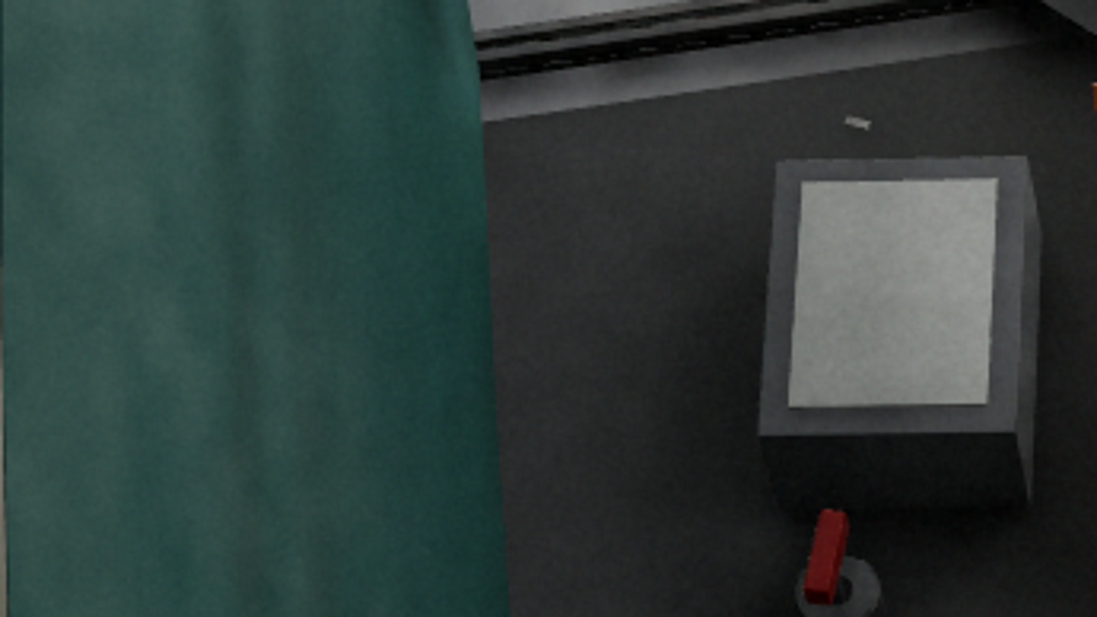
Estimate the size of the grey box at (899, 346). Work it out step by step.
Real span ≈ 17.8 cm
Edges: (899, 159), (899, 508)
Apparent span = 508 − 159 = 349 px
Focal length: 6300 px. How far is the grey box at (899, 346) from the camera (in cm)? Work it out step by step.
Distance = focal length × real span / apparent span = 6300 × 17.8 / 349 = 321.3 cm
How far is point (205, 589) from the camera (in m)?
2.456
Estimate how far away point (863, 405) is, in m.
3.145
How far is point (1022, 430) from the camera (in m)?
3.162
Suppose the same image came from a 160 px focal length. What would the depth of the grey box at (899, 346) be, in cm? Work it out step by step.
Distance = focal length × real span / apparent span = 160 × 17.8 / 349 = 8.2 cm
